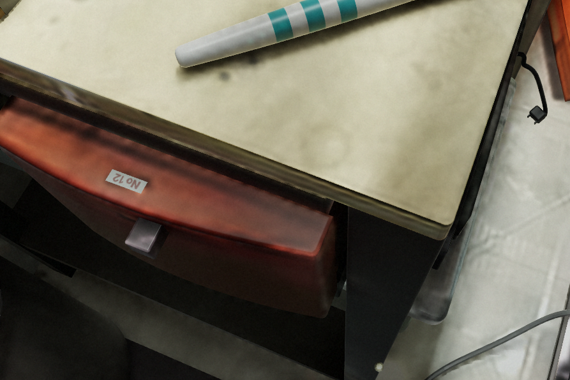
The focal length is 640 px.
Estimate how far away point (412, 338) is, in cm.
108.1
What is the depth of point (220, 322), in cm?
90.7
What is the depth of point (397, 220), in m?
0.21
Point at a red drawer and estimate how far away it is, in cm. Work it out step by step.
Position in the image: (150, 191)
Endpoints: (12, 159), (338, 266)
Size in the image = √((338 - 12)² + (266 - 159)²) = 343 px
Physical size ≈ 14.3 cm
Depth = focal length · physical size / size in the image = 640 · 14.3 / 343 = 26.7 cm
